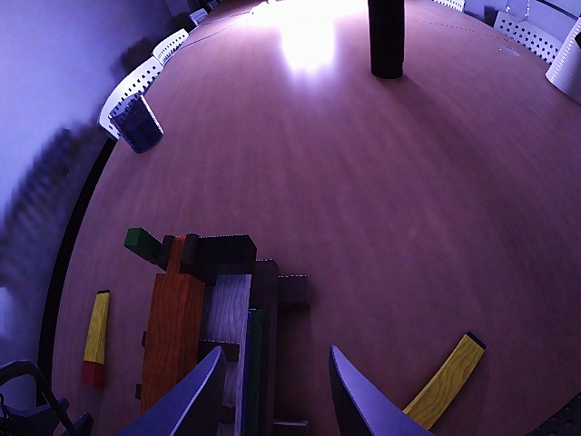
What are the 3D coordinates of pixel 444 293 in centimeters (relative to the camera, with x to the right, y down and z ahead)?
(14.2, 7.0, 20.1)

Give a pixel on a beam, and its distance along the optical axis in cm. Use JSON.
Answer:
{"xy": [169, 359], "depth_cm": 11.4}

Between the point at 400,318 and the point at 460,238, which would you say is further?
the point at 460,238

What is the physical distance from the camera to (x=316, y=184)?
0.301 m

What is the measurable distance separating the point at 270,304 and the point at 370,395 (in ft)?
0.431

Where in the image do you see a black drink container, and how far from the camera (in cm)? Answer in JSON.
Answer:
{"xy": [385, 18], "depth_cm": 31.8}

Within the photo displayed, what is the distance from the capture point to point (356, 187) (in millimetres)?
288

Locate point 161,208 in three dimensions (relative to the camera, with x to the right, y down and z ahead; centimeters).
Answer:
(-18.4, -1.4, 33.5)

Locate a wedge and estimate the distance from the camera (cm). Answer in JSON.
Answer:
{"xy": [438, 394], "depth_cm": 14.6}

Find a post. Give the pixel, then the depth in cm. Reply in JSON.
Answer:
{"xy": [190, 248], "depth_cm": 14.6}

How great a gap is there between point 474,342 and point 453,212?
14.1 centimetres

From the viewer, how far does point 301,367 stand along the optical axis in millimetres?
194

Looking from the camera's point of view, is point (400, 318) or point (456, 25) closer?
point (400, 318)

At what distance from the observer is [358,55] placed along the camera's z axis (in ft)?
1.639

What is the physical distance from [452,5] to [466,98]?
1245 mm

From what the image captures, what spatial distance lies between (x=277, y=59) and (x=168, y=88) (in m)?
0.324

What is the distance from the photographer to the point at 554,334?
140 millimetres

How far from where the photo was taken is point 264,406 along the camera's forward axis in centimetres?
14.5

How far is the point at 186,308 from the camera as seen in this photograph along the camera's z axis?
0.429 ft

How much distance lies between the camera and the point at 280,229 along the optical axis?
27.6 centimetres

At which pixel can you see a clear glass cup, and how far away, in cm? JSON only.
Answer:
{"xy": [136, 135], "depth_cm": 40.0}

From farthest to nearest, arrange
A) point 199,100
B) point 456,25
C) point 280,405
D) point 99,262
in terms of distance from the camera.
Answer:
point 456,25 > point 199,100 > point 99,262 > point 280,405
